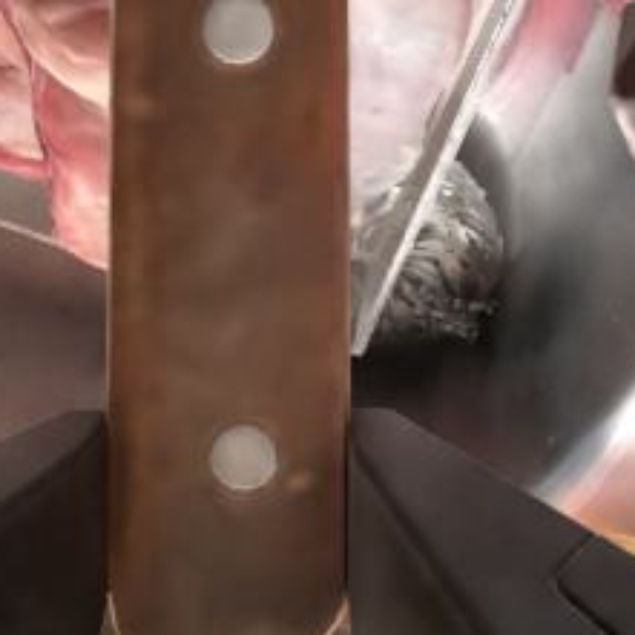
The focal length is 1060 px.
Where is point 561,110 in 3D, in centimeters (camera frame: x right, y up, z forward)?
(8.7, 7.3, 38.2)

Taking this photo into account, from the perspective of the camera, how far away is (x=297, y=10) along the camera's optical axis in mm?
86

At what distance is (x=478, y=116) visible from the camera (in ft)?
1.316

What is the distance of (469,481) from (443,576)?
0.017 metres

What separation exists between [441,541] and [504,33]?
235mm

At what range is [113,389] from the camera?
0.089m

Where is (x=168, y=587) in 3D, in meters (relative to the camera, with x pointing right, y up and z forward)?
(-0.013, -0.023, 0.089)

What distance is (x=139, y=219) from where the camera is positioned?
0.087 metres

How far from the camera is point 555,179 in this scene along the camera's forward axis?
39.5 cm

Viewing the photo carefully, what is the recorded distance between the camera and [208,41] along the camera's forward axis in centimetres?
8.6

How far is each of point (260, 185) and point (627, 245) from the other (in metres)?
0.265

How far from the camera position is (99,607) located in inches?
3.39

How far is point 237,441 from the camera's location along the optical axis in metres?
0.088

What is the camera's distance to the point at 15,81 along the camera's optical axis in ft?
1.143

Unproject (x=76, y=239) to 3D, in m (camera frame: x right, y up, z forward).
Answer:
(-0.067, 0.021, 0.293)

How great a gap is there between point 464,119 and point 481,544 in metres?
0.248

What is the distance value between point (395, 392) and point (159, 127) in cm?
36.1
